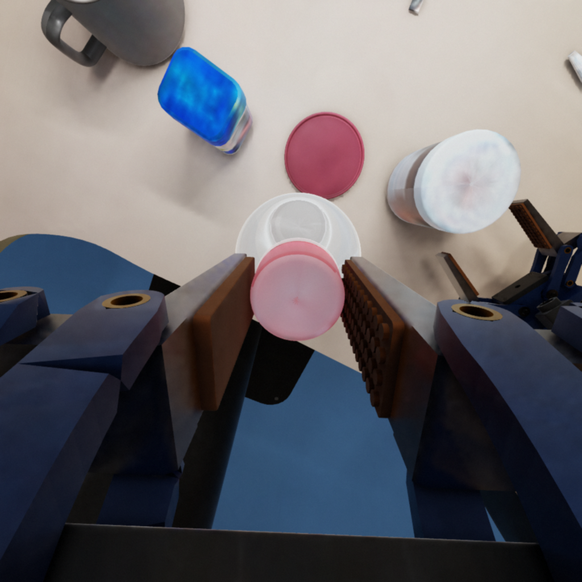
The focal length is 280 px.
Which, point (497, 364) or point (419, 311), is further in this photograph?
point (419, 311)

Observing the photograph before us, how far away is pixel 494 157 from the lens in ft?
0.763

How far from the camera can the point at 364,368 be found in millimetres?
63

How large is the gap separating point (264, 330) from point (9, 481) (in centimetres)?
78.0

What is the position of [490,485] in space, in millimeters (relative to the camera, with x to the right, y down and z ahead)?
(30, 29, 42)

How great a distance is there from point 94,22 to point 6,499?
13.78 inches

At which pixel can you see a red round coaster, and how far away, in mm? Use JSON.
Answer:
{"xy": [315, 160], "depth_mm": 331}

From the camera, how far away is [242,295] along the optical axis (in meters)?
0.079

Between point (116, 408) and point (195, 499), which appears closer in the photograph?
point (116, 408)

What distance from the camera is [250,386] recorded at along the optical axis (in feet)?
2.815

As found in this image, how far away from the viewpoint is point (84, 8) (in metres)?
0.218

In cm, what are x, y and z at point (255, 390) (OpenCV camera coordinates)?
(-10.8, 30.1, 86.2)

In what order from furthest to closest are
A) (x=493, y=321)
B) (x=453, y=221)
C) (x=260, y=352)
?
(x=260, y=352) → (x=453, y=221) → (x=493, y=321)

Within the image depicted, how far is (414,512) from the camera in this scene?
0.042 m

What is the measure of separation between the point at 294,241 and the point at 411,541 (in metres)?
0.091

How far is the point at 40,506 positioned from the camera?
0.014 m

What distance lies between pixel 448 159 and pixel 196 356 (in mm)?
263

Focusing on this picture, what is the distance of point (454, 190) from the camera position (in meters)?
0.241
